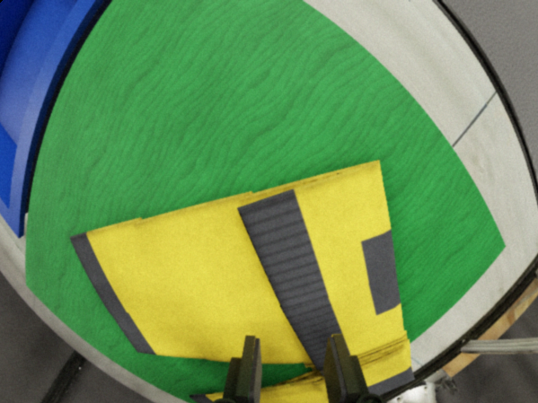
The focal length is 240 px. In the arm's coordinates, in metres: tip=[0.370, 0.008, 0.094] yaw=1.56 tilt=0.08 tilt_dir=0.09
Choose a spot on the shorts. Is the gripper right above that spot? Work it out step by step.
Shorts: at (283, 266)
Going straight down, the gripper lands at: (290, 309)
Error right in the image: about -0.005 m
Error up in the image: about 0.035 m
Image right, in the arm's axes = (cos(yaw), sin(yaw)) = (cos(1.56), sin(1.56)) = (0.011, 1.000)
Image up, in the arm's axes = (-sin(yaw), cos(yaw)) = (-1.000, 0.011)
Move = error right * image right + error up * image up = -0.005 * (0.011, 1.000) + 0.035 * (-1.000, 0.011) = (-0.035, -0.005) m
New position = tip + move = (0.370, 0.008) + (-0.035, -0.005) = (0.335, 0.003) m
Length of the move = sqrt((-0.035)^2 + (-0.005)^2) = 0.035 m
Lined up (within 0.02 m)? 0.035 >= 0.02, so no
